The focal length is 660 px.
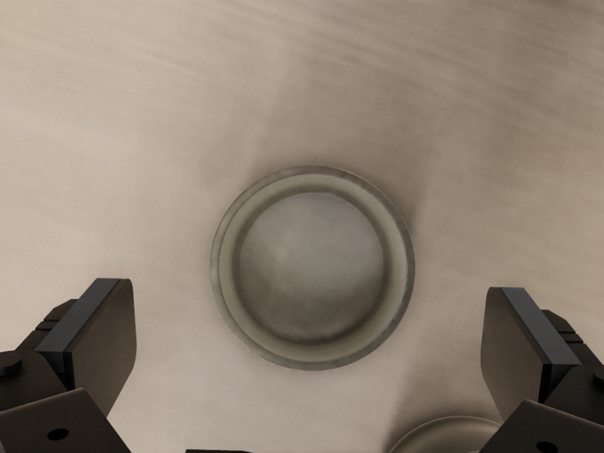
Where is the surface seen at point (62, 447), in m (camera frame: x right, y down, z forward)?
(-0.028, 0.026, 0.078)

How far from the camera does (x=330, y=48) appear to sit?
22.0cm

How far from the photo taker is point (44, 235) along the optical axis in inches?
8.57

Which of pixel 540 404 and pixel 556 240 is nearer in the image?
pixel 540 404

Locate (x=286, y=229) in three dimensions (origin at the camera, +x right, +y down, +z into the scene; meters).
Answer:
(-0.005, 0.001, 0.213)

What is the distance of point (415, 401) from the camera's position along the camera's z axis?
21.5 centimetres

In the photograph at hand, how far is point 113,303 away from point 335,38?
125 mm

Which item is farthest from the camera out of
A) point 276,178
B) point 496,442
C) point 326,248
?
point 326,248

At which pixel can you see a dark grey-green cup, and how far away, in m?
(321, 245), 0.213 m

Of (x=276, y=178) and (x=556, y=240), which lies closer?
(x=276, y=178)

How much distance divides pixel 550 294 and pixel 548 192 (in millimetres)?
33

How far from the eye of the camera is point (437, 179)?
0.714 feet

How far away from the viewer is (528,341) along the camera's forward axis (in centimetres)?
11.9

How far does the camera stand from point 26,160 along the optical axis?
219 mm

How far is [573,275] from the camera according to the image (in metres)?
0.216

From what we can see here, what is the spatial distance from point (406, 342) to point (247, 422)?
58 millimetres

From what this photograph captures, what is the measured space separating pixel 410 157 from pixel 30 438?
0.531 ft

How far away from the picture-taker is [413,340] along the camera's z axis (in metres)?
0.216
